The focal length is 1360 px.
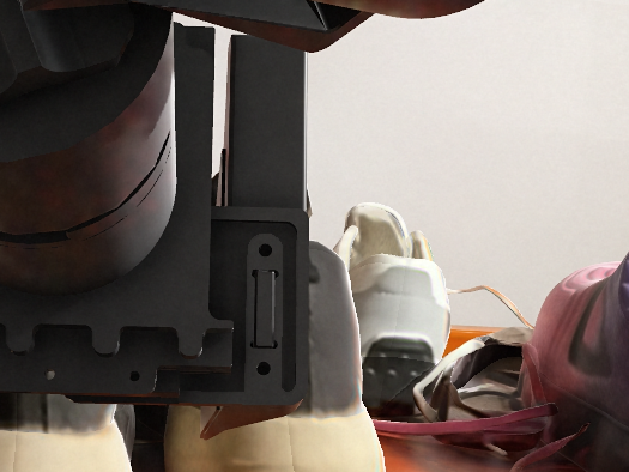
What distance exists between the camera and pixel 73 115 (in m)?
0.221

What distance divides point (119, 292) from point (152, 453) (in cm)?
31.7

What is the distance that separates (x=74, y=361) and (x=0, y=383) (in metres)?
0.018

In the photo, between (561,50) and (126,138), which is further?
(561,50)

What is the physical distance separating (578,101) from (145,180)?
80.2cm

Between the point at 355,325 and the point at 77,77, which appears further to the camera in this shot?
the point at 355,325

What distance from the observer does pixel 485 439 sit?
2.192 ft

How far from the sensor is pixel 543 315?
744 mm

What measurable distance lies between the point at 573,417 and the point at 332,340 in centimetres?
17.3

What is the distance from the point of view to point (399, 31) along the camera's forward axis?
39.86 inches

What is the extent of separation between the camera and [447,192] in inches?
40.44

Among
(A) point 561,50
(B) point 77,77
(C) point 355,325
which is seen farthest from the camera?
(A) point 561,50

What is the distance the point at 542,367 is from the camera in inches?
28.17

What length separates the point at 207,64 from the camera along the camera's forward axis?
13.18 inches

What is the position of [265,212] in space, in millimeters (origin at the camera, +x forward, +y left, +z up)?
(344, 12, 6)

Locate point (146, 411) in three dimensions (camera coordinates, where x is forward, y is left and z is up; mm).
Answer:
(660, 82, -86)

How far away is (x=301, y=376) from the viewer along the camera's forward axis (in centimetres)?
33.4

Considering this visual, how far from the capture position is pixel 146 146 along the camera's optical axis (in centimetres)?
25.1

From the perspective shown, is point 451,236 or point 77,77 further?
point 451,236

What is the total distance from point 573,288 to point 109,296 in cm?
45.6

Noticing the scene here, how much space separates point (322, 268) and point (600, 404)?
0.174 m

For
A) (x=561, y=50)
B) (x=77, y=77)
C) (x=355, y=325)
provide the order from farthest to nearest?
(x=561, y=50), (x=355, y=325), (x=77, y=77)

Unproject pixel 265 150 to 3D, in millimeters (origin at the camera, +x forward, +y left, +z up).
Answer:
(355, 13, 22)
